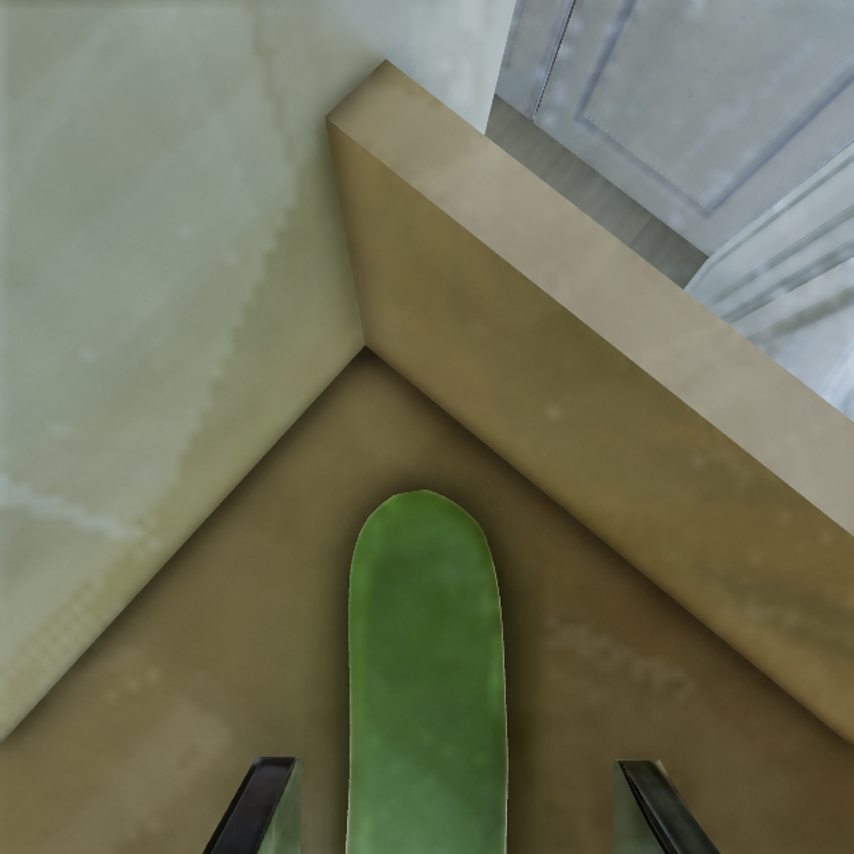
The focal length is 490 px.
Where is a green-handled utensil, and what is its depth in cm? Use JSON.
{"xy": [439, 734], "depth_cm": 10.2}
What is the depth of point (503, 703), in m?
0.105
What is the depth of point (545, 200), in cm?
5.8
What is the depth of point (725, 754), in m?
0.124
